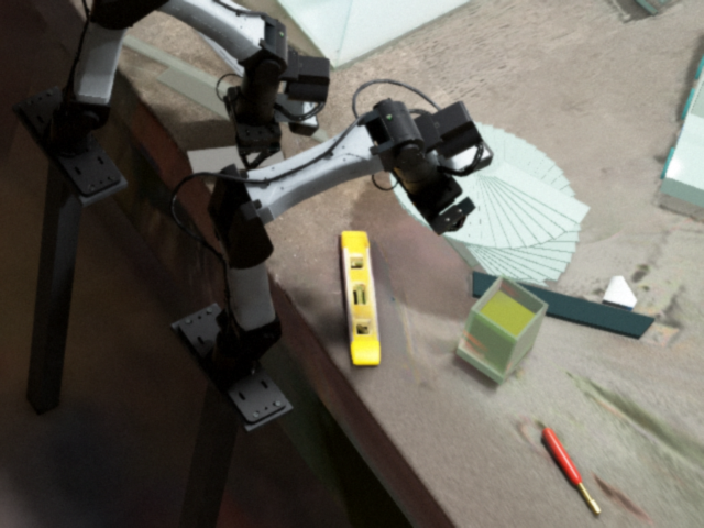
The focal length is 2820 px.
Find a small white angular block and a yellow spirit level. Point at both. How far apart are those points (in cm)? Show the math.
Small white angular block: at (619, 299), depth ≈ 431.8 cm
Yellow spirit level: at (364, 318), depth ≈ 422.5 cm
Gap in the image plane ≈ 39.1 cm
Depth gap = 431.8 - 422.5 = 9.3 cm
Straight-line distance = sqrt(gap in the image plane^2 + depth gap^2) = sqrt(39.1^2 + 9.3^2) = 40.2 cm
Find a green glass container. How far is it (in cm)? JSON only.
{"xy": [502, 353], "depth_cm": 415.7}
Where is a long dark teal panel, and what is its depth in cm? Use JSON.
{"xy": [579, 309], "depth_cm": 429.8}
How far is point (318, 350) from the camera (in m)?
4.225
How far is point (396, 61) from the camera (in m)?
4.529
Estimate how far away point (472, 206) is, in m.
3.934
